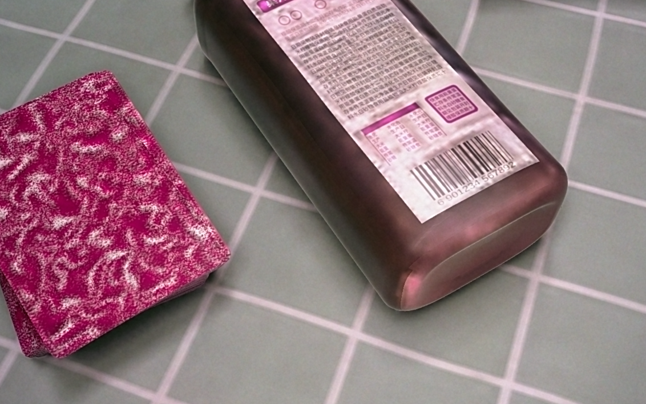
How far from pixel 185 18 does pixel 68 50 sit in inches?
1.79

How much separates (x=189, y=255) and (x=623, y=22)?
192 millimetres

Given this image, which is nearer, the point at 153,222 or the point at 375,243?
the point at 375,243

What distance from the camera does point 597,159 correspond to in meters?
0.303

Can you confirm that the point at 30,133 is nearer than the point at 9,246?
No

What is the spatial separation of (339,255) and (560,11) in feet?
0.454

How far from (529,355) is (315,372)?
0.211 feet

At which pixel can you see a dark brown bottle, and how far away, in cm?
[384, 154], 25.1 cm

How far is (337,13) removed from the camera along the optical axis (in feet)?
0.925

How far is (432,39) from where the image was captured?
0.278 m

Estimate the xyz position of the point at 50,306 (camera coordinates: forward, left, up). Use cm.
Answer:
(25.2, 7.8, -3.0)

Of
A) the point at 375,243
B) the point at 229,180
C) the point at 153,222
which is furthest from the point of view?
the point at 229,180

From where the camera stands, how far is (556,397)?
0.256 metres

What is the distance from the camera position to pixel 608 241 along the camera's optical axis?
28.4 cm

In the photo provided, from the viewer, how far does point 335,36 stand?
27.7 cm

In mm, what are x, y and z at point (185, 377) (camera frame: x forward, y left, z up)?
(259, 41, -52)

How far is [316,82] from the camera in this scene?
10.52 inches

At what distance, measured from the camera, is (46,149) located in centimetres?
28.1
